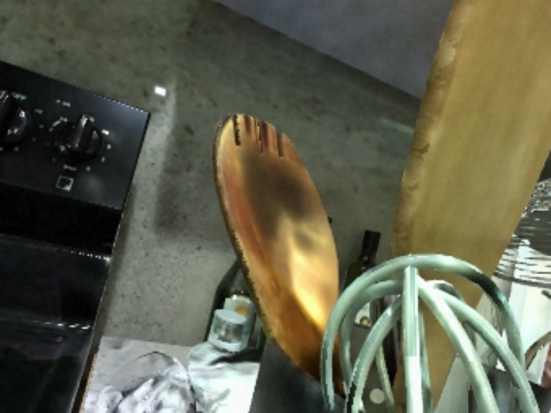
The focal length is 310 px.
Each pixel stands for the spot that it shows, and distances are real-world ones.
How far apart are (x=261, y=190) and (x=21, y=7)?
0.54 metres

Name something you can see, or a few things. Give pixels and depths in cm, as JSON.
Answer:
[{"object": "stove knob", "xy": [10, 122], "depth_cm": 29.9}, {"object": "flat wooden spatula", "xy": [496, 156], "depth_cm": 8.7}, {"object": "whisk", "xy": [397, 281], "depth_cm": 6.4}]

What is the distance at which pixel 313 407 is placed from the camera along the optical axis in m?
0.07

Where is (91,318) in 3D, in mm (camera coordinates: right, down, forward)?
(-220, 133, 346)

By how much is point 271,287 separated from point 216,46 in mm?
537

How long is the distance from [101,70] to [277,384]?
528 millimetres

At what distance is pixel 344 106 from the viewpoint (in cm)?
64.7

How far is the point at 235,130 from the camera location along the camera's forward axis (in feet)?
0.42

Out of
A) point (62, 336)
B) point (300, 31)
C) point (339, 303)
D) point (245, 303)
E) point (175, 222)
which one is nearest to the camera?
point (339, 303)

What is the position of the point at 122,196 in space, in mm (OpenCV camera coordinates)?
(-182, -11, 348)

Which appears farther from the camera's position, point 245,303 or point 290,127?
point 290,127

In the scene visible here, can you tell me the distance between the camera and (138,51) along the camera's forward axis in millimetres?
479

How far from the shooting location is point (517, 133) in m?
0.09

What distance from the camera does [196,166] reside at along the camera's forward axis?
1.706 ft

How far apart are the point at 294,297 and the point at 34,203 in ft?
1.09

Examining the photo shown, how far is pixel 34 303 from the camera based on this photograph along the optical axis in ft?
1.05

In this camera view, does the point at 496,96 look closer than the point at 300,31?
Yes

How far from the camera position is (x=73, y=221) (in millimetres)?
327
